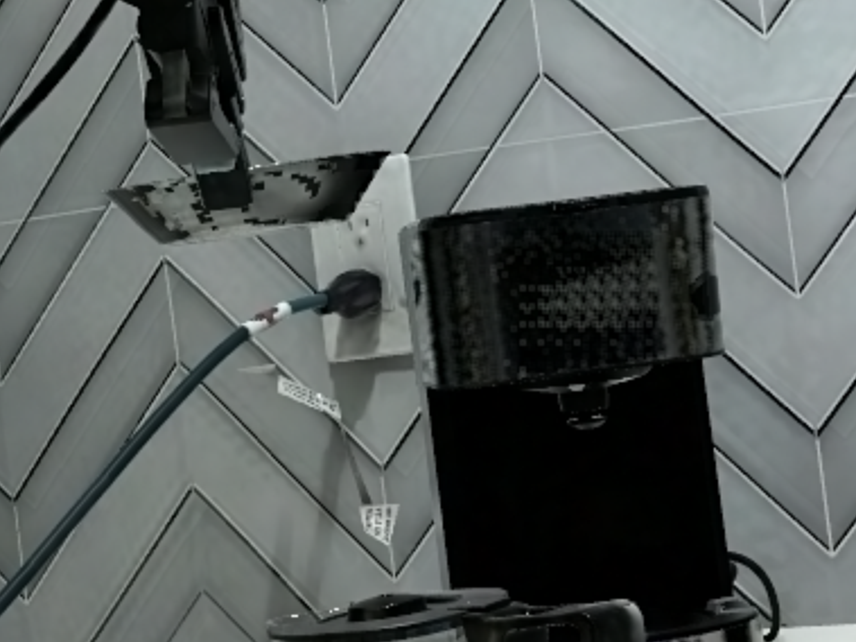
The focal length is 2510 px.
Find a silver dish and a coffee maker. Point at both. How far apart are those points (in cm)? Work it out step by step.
Silver dish: at (276, 197), depth ≈ 111.7 cm
Coffee maker: at (606, 288), depth ≈ 117.4 cm
Gap in the image plane ≈ 15.0 cm
Depth gap = 117.4 - 111.7 = 5.7 cm
Distance = √(gap in the image plane² + depth gap²) = √(15.0² + 5.7²) = 16.0 cm
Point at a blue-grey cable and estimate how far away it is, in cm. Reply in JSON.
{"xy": [3, 600], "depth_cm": 127.6}
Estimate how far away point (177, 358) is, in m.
1.629
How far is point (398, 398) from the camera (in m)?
1.556
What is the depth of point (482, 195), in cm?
152.5
